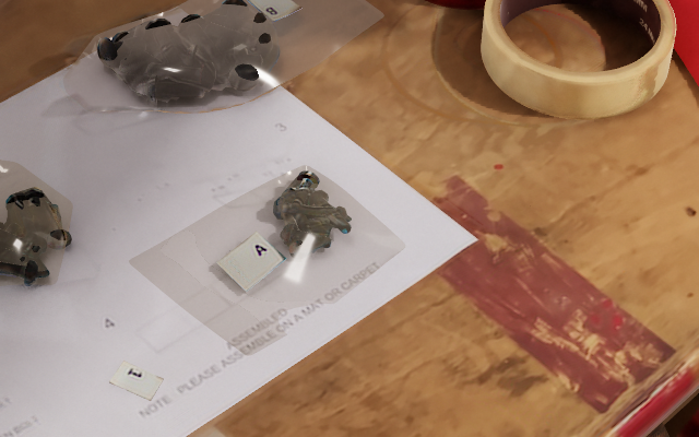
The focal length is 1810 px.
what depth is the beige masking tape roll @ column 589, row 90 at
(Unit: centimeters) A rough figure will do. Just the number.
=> 86
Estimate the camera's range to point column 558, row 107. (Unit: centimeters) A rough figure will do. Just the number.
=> 87
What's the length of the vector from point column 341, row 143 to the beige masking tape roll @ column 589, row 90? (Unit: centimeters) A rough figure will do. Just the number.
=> 12
